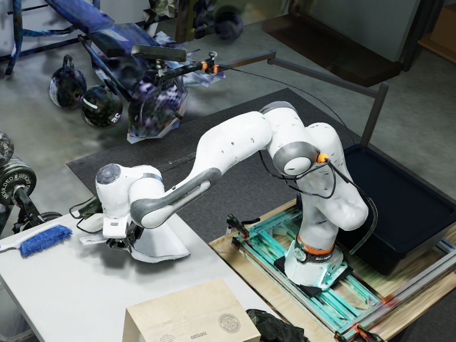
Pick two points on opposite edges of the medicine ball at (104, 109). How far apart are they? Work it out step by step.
True size ≈ 25.9 cm
Edge pixels: (84, 94), (118, 120)
Size in the image = √((118 - 84)² + (120 - 94)²) = 43 px
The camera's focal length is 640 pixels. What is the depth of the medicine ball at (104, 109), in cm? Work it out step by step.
Distance from the camera = focal length · true size / size in the image = 640 · 25.9 / 43 = 385.5 cm
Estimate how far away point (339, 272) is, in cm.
209.6
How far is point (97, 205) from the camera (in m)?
1.828
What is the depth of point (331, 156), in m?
1.677
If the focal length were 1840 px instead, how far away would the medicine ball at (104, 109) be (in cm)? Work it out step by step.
Distance from the camera = focal length · true size / size in the image = 1840 · 25.9 / 43 = 1108.3 cm
